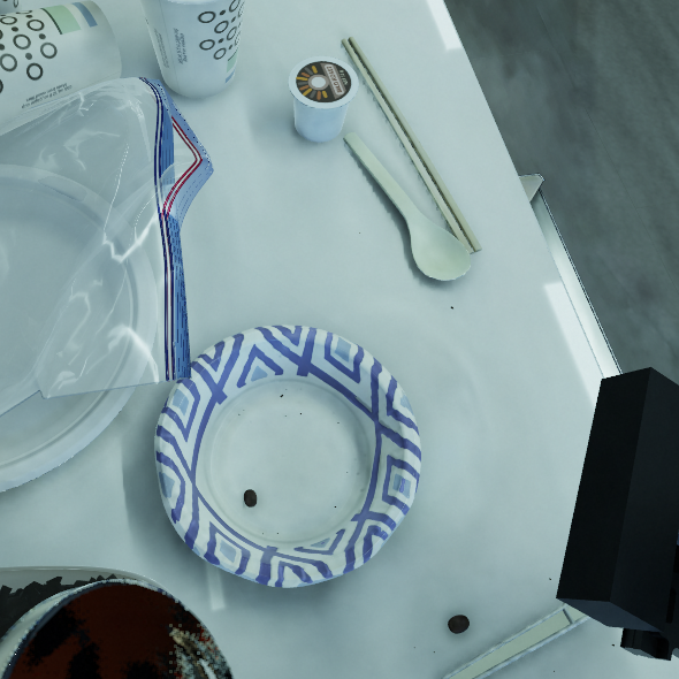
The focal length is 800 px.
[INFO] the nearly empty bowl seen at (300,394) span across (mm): 149
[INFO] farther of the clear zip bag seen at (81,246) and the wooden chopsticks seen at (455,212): wooden chopsticks
